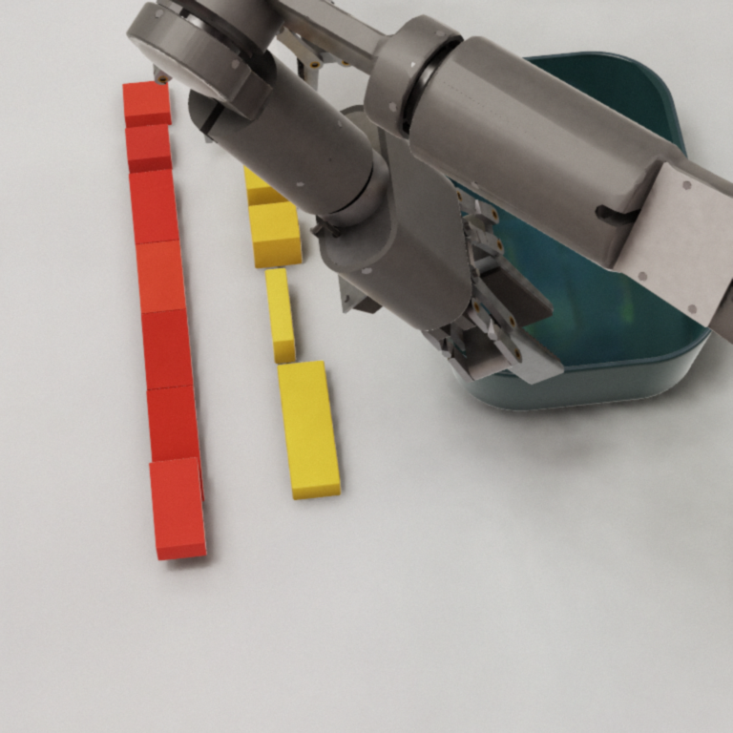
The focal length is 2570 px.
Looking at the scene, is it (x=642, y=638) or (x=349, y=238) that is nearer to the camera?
(x=349, y=238)

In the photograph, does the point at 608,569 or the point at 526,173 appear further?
the point at 608,569

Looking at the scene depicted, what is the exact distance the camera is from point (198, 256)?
1.58m

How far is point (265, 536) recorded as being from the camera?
1.45m

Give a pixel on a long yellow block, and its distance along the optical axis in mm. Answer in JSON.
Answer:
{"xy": [295, 401], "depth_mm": 1494}

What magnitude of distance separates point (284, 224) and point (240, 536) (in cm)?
21.2

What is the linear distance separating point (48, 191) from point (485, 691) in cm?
45.2

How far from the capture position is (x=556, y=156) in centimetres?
106.1

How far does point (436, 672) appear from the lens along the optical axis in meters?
1.40

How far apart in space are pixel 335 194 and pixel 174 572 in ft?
1.03

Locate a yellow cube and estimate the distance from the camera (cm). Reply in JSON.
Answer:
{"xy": [277, 230], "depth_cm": 155.6}

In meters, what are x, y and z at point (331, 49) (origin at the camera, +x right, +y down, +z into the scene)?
(-0.015, -0.140, 1.133)

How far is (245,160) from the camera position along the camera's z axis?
1.18 metres

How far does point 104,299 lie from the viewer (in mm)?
1561

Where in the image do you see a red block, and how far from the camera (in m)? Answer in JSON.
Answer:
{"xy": [147, 195], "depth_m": 1.593}

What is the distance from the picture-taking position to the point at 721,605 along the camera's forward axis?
4.644 feet

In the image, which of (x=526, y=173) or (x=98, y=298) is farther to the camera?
(x=98, y=298)

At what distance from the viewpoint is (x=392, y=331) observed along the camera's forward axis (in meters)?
1.54

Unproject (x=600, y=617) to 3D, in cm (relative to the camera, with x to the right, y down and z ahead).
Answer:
(12.9, 13.8, 141.3)

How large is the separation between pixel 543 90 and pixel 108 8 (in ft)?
2.29
